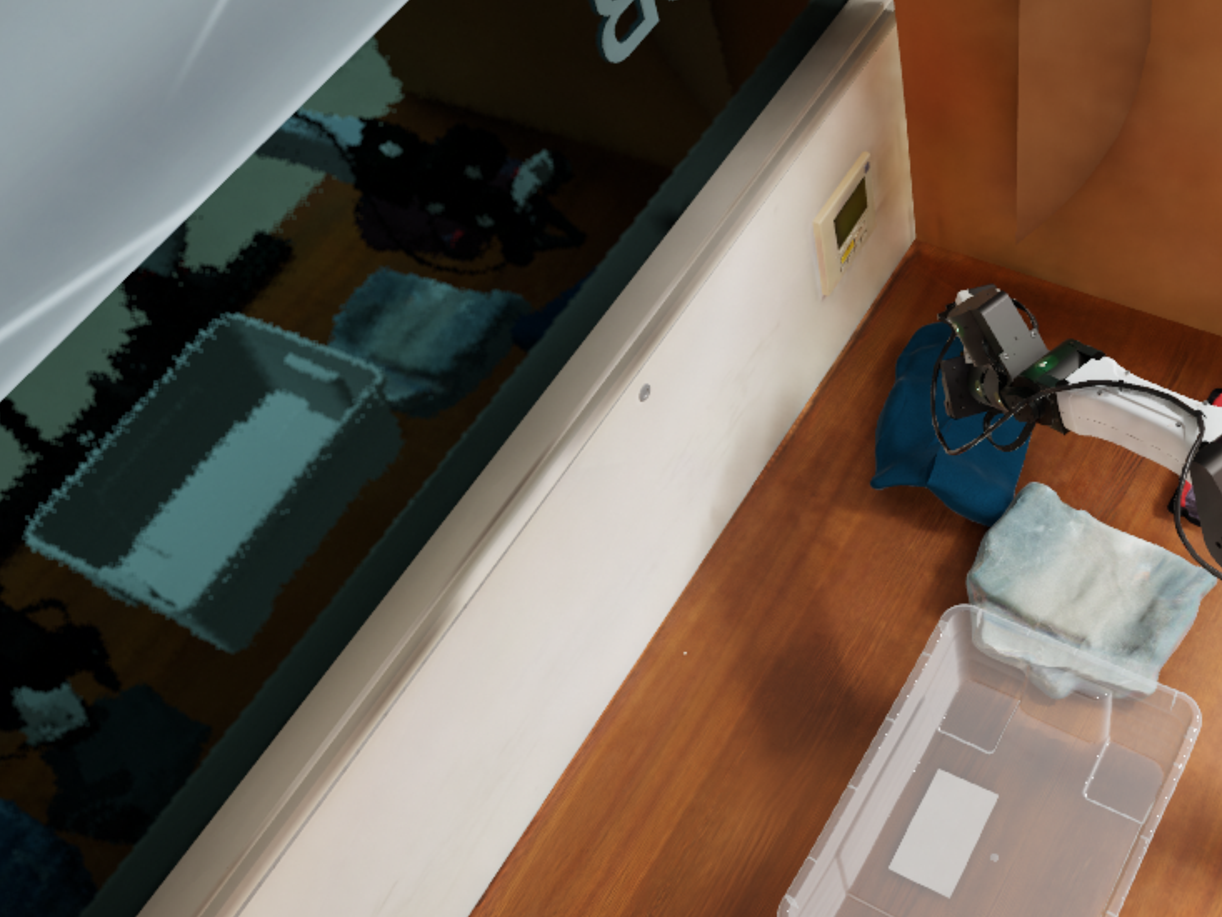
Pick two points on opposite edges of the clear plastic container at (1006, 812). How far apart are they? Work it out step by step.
Actual span ~ 27.3 cm
Opposite edges: (862, 762), (1126, 894)
Apparent span = sqrt((1126 - 862)**2 + (894 - 762)**2) = 295 px
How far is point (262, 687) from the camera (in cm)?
109.8
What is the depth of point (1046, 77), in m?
1.545
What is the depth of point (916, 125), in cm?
172.1
